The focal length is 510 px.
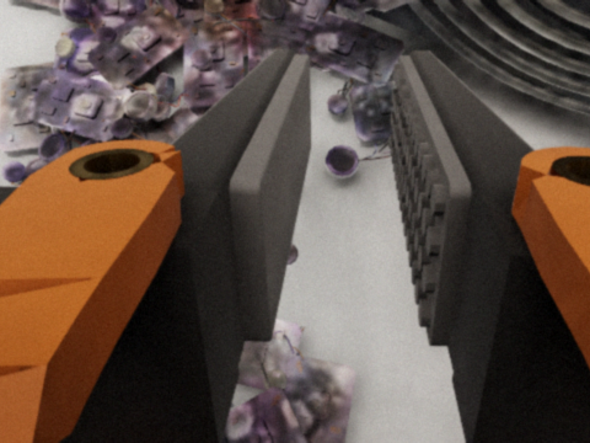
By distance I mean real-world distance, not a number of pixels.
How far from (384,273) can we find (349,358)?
0.021 meters

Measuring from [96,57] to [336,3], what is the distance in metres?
0.066

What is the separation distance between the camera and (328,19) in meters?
0.137

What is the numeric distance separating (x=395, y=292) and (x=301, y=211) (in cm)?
3.0

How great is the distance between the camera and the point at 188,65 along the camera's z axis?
0.134m

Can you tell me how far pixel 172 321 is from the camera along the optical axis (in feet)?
0.130

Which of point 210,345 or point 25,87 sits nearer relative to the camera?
point 210,345

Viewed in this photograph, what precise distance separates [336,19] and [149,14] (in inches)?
1.98

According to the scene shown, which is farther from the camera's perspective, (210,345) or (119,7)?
(119,7)

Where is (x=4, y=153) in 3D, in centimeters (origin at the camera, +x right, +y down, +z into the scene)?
(-7.6, -1.8, 13.9)

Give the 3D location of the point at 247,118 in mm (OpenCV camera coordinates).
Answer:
(-6, -13, 63)

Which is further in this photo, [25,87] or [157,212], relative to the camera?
[25,87]

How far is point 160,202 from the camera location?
0.112 feet

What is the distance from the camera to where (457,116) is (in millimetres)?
63

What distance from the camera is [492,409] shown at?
0.042 meters

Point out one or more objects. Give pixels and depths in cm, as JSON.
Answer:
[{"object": "circuit board", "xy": [368, 107], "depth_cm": 12.9}]

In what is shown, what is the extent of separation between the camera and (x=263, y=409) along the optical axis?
110mm

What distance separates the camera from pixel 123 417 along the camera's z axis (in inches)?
1.78
